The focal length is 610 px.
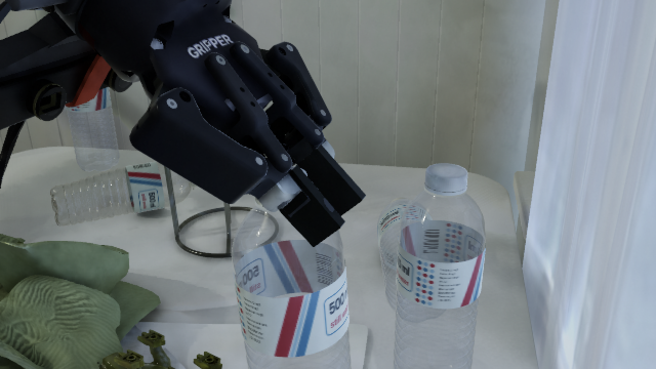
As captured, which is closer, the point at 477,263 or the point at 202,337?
the point at 477,263

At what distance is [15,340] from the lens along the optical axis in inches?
19.57

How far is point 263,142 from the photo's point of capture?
0.30 m

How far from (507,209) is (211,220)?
1.265 feet

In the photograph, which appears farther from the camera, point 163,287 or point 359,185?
point 359,185

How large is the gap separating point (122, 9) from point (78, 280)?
0.33 metres

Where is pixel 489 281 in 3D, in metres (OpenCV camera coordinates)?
(0.171, 0.103, 0.652)

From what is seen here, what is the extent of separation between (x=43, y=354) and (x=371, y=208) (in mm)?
445

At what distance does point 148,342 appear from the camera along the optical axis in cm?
47.9

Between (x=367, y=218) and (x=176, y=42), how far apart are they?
0.52 meters

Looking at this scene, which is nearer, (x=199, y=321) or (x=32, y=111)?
(x=32, y=111)

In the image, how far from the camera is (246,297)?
0.33 meters

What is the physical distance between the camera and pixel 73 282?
53.2 cm

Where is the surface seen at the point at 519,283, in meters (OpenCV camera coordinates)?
(0.201, 0.104, 0.648)

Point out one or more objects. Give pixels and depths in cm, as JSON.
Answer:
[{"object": "water bottle", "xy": [438, 236], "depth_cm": 42.3}, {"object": "metal wire holder", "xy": [172, 202], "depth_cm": 72.3}]

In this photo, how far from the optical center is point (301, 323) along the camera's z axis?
330mm

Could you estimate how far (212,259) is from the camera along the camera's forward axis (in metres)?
0.70

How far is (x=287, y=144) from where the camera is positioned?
0.34 meters
